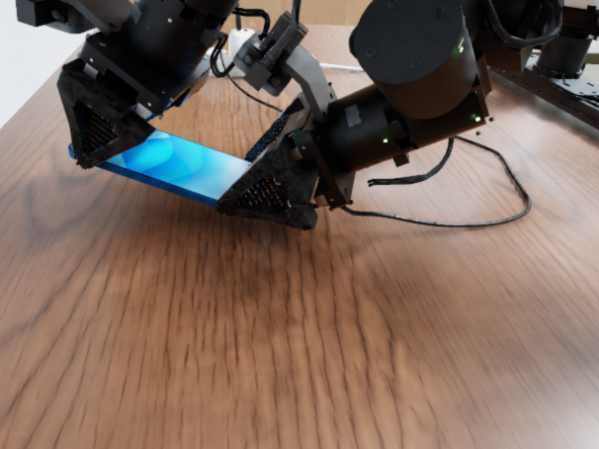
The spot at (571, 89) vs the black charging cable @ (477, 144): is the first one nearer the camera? no
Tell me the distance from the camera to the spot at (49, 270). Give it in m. about 0.327 meters
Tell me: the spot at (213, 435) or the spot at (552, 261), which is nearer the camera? the spot at (213, 435)
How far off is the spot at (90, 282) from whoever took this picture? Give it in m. about 0.319 meters
